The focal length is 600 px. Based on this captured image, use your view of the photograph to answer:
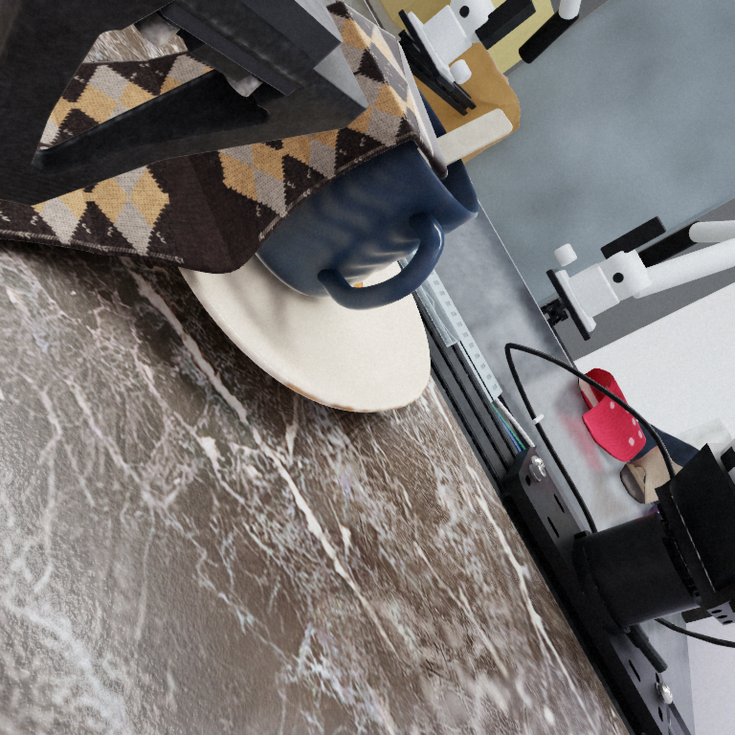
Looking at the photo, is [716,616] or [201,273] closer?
[201,273]

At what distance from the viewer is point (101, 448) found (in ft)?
0.55

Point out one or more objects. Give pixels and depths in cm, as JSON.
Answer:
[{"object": "flat stick", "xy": [487, 124], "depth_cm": 30.3}]

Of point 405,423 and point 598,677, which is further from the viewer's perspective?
point 598,677

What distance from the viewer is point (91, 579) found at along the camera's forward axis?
0.486 ft

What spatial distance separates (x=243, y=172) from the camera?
21.0 cm

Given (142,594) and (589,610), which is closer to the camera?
(142,594)

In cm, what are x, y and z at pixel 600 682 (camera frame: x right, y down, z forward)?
(14.9, 20.2, 38.4)

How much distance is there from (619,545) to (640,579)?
0.079 feet

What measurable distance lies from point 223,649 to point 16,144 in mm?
137

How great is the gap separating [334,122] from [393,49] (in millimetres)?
151

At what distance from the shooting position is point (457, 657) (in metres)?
0.27

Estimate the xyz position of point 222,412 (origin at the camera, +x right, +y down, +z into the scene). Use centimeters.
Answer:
(-5.2, 1.6, 21.6)

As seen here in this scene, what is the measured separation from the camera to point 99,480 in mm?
163

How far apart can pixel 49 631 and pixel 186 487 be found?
0.190 ft

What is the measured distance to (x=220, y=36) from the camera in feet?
0.29

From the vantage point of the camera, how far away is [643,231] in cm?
78.8

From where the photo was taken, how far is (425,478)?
0.32 metres
